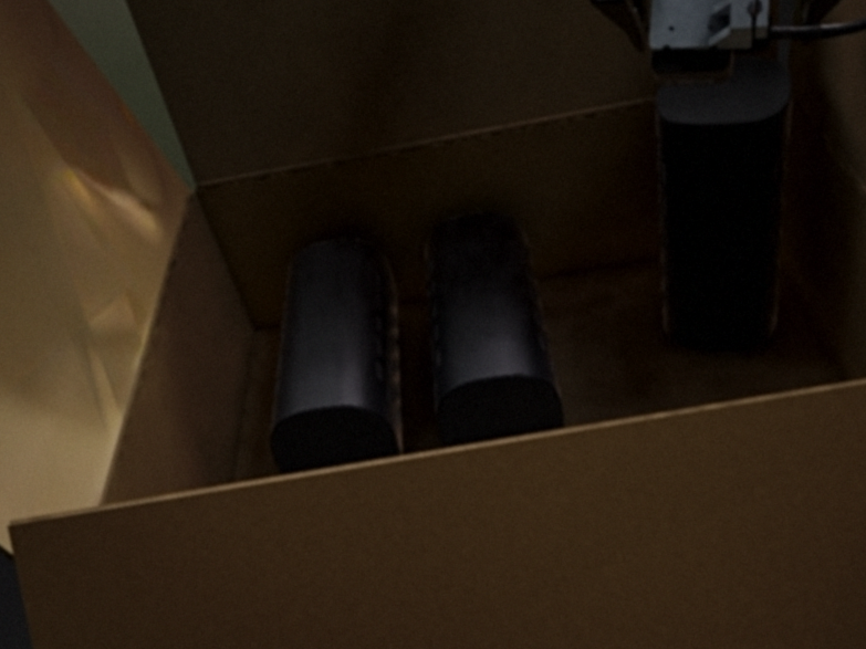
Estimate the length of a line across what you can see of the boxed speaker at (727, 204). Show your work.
Physical span ≈ 8.6 cm
Edge pixels: (659, 204), (783, 204)
Span in pixels = 783 − 659 = 124 px
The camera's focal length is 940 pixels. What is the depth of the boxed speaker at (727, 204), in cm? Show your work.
Distance = focal length × physical span ÷ span in pixels = 940 × 8.6 ÷ 124 = 65.2 cm
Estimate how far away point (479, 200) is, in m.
0.800
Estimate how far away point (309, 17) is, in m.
0.701
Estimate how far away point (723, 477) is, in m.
0.405
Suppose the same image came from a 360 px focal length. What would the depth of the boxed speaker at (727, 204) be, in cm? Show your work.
Distance = focal length × physical span ÷ span in pixels = 360 × 8.6 ÷ 124 = 25.0 cm
